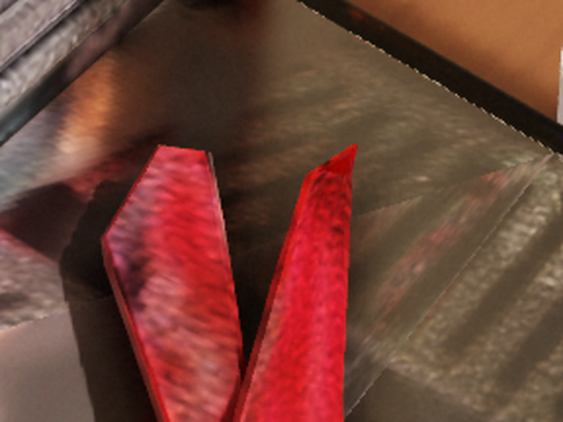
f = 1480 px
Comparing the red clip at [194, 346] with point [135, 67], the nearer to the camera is the red clip at [194, 346].
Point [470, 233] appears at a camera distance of 15.4 centimetres.
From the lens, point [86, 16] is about 16.3 centimetres away.
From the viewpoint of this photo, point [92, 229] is 15.3 centimetres away.
